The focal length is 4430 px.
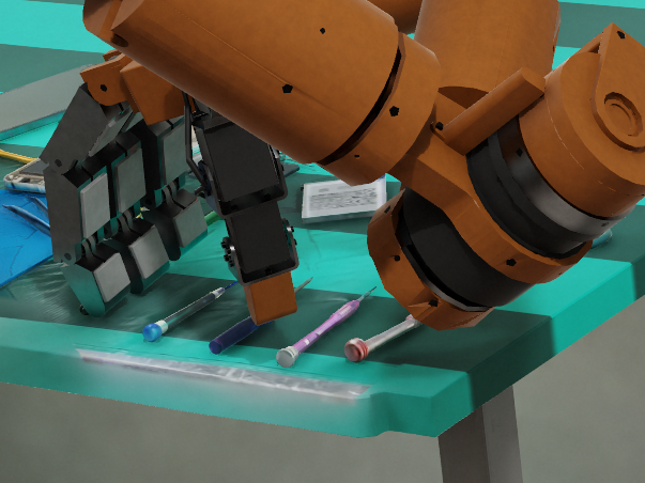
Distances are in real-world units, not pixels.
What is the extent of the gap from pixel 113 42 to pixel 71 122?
55.9 cm

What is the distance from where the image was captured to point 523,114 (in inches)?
81.96

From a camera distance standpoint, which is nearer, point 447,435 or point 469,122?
point 469,122

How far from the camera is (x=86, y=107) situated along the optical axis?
2572 mm

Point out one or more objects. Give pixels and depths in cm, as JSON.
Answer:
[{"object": "purple screwdriver", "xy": [291, 355], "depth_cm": 253.3}]

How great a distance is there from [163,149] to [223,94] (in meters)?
0.628

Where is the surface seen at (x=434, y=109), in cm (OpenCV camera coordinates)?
(5.3, -6.3, 210.8)

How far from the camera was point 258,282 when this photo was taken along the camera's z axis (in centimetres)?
249.3

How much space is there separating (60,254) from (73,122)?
3.76 inches

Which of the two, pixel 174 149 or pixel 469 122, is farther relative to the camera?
pixel 174 149

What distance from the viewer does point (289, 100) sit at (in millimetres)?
2038

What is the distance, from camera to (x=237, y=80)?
6.658 feet

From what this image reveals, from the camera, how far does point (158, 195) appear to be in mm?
2687

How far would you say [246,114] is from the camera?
2047 millimetres

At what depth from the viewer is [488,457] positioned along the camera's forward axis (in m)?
2.591

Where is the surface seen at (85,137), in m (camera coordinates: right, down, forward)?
(-0.138, -0.061, 2.583)

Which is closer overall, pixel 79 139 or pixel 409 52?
pixel 409 52

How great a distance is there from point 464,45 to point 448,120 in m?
0.125
